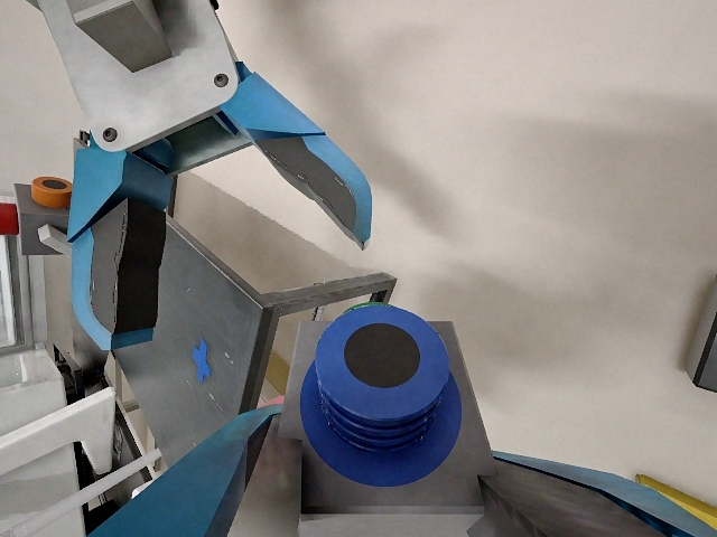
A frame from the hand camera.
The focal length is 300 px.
I'm trying to figure out if the blue ribbed cylinder at (x=370, y=370) or the white pipette stand at (x=39, y=441) is closer to the camera. Which?
the blue ribbed cylinder

Where along the depth axis is the spot at (x=176, y=297), counting from the camera?
around 27.6 cm

From where the camera stands, is the spot at (x=252, y=384) or the spot at (x=122, y=433) closer?
the spot at (x=252, y=384)

Need depth of the spot at (x=243, y=90) from the camera.
around 13.2 cm

Find the depth of the spot at (x=278, y=124).
around 13.0 cm

i need the depth for the spot at (x=359, y=237)
around 12.8 cm

What's the camera's distance to the spot at (x=264, y=139)?
around 13.9 cm

